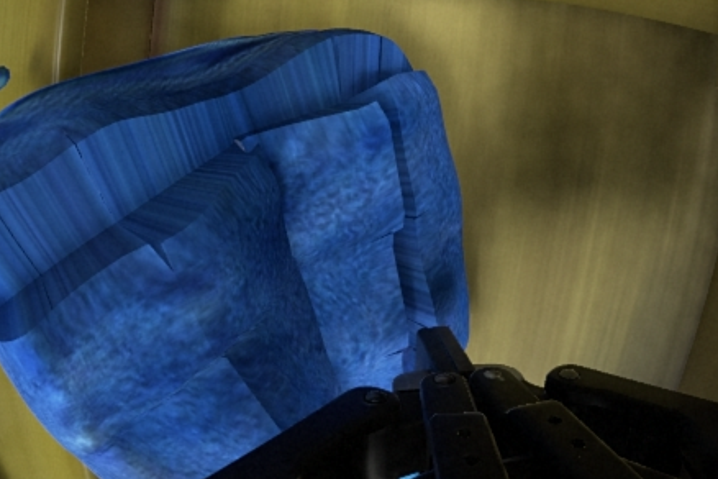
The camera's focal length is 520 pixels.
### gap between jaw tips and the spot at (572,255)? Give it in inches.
3.8

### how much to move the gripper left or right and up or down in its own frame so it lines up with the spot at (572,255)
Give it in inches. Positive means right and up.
3.1, 0.7

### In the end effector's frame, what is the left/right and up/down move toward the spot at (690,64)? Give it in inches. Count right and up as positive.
4.8, 4.3

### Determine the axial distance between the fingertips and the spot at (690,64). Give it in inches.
1.3

